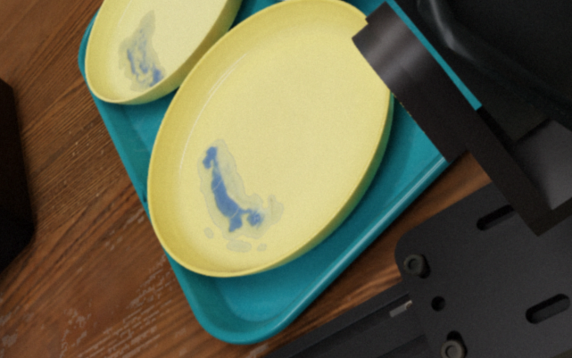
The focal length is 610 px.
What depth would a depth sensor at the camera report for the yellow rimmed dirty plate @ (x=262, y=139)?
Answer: roughly 0.386 m
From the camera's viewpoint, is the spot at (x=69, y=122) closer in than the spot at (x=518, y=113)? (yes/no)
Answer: no
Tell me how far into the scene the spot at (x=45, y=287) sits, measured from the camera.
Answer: roughly 0.487 m
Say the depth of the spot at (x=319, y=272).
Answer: roughly 0.324 m
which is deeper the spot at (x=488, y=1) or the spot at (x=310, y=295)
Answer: the spot at (x=310, y=295)
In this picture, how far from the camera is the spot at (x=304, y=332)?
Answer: roughly 0.318 m
